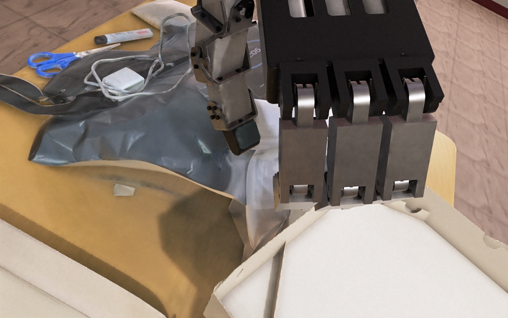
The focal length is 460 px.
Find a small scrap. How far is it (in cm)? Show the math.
Position in the image: (124, 192)
Edge pixels: (113, 188), (134, 190)
Apparent span = sqrt((134 - 113)**2 + (190 - 188)**2) = 21 px
Real span ~ 2.8 cm
Distance = focal length * real span / apparent span = 460 * 2.8 / 21 = 61.3 cm
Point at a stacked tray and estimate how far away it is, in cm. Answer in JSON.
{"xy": [273, 311], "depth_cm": 43.5}
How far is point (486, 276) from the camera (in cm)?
59.1
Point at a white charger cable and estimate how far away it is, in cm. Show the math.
Position in the image: (135, 94)
Edge pixels: (104, 95), (189, 41)
Apparent span = sqrt((189 - 104)**2 + (95 - 41)**2) = 101 px
Real span ~ 15.2 cm
Distance = focal length * real span / apparent span = 460 * 15.2 / 101 = 69.2 cm
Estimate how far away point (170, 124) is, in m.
0.584
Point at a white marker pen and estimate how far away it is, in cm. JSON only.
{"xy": [111, 37], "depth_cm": 85.6}
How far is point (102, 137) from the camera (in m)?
0.610
